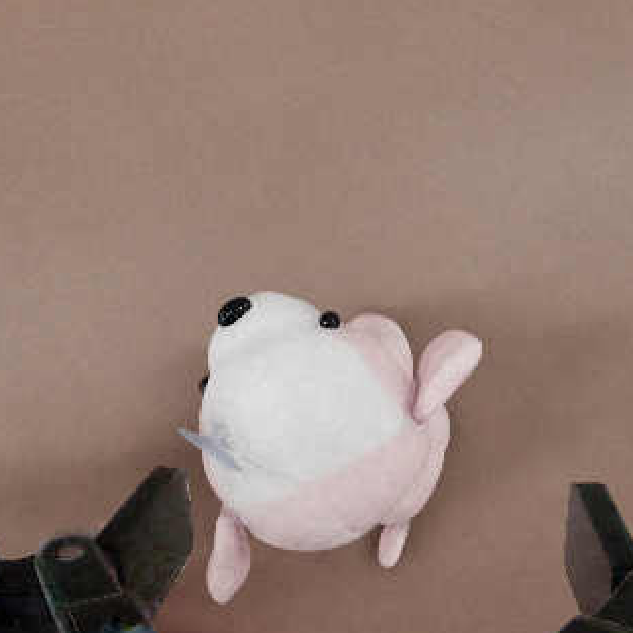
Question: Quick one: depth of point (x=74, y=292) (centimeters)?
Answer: Roughly 46.5 centimetres from the viewpoint.

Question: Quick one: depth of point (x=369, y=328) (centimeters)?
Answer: Roughly 39.9 centimetres from the viewpoint.

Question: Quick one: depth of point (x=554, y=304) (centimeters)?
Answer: Roughly 41.5 centimetres from the viewpoint.

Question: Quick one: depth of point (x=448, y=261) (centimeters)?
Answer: Roughly 42.5 centimetres from the viewpoint.

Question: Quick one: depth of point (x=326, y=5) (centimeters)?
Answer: Roughly 43.3 centimetres from the viewpoint.

